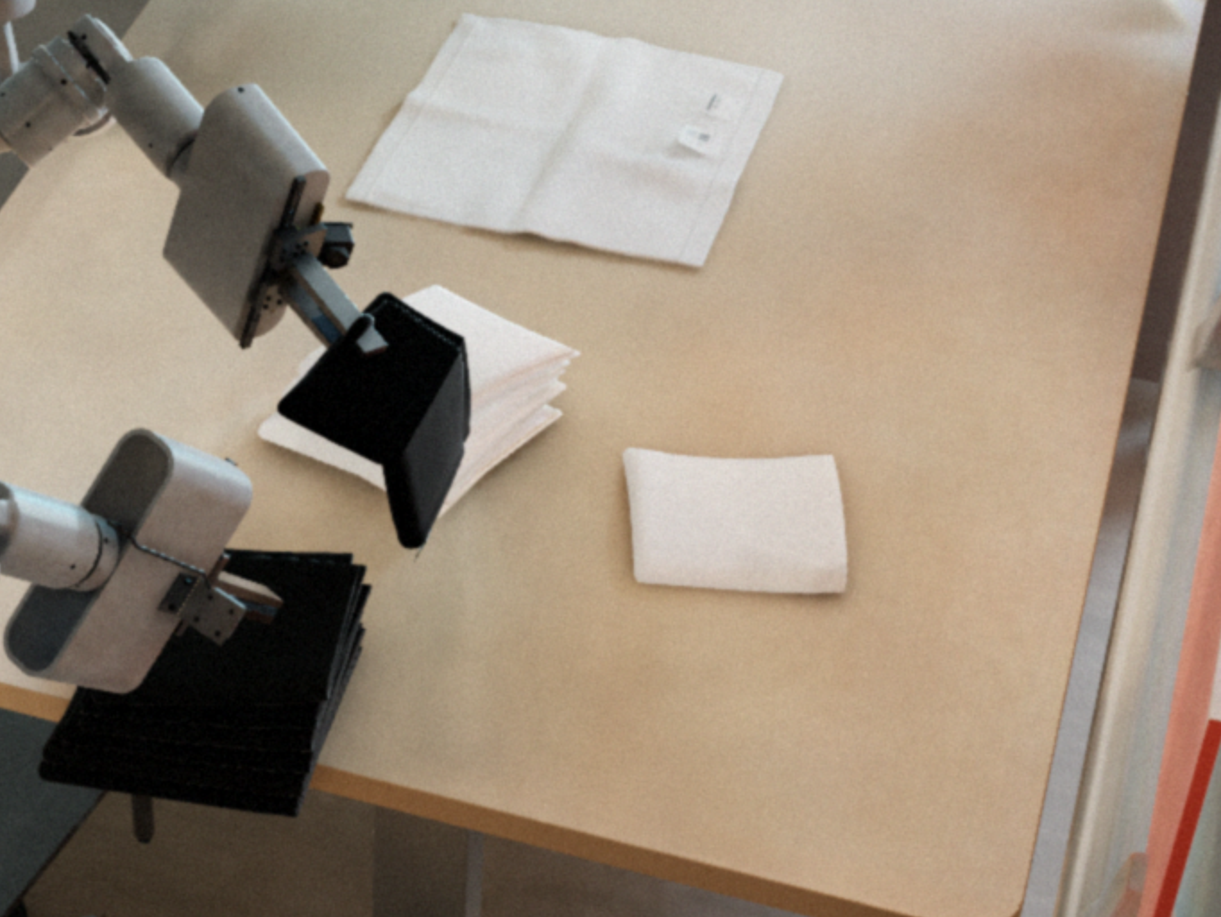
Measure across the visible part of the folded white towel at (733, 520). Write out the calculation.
Real span ≈ 15.4 cm
Endpoints: (630, 517), (844, 525)
Apparent span = √((844 - 630)² + (525 - 517)²) = 214 px
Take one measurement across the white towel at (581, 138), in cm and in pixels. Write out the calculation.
Real span ≈ 30.0 cm
Endpoints: (401, 107), (744, 167)
Apparent span = √((744 - 401)² + (167 - 107)²) = 348 px
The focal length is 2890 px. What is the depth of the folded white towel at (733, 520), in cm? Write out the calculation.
Depth = focal length · real span / apparent span = 2890 · 15.4 / 214 = 208.0 cm
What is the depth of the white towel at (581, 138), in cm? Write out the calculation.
Depth = focal length · real span / apparent span = 2890 · 30.0 / 348 = 249.1 cm
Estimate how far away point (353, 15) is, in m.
2.630
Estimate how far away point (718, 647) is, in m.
2.026
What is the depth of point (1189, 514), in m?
2.048
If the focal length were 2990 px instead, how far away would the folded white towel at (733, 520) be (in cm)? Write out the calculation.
Depth = focal length · real span / apparent span = 2990 · 15.4 / 214 = 215.2 cm
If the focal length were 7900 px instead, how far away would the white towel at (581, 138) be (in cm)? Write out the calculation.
Depth = focal length · real span / apparent span = 7900 · 30.0 / 348 = 681.0 cm
